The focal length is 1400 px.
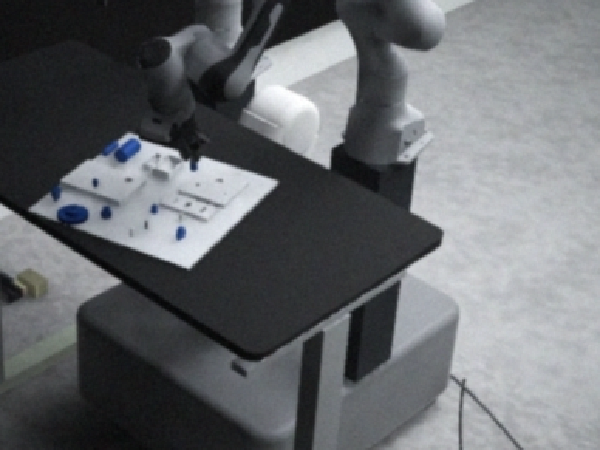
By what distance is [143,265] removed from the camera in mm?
2738

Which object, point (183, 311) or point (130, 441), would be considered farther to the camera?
point (130, 441)

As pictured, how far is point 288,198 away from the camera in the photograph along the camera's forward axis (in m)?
2.98

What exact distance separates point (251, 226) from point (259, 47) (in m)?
0.40

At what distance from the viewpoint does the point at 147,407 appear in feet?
11.54

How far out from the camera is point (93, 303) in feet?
11.90

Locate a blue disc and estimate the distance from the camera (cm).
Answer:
(70, 214), 282.8 cm

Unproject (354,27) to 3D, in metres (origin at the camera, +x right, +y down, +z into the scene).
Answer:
(0.118, -0.425, 2.997)

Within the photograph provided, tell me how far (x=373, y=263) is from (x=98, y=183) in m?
0.60

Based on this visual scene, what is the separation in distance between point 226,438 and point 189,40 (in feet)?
3.52

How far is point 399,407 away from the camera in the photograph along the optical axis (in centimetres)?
367.6

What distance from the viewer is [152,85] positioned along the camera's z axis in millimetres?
2680

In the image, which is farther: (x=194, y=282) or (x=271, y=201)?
(x=271, y=201)

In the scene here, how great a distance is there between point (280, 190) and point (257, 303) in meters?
0.41

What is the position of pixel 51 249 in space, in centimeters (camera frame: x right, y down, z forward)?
(-78.2, 7.8, 439.6)

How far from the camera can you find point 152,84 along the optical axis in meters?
2.68

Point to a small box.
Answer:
(34,288)

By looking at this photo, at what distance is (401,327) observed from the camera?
3637 millimetres

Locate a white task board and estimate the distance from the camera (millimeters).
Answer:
(209,192), 2949 millimeters

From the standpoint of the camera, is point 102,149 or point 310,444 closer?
point 310,444
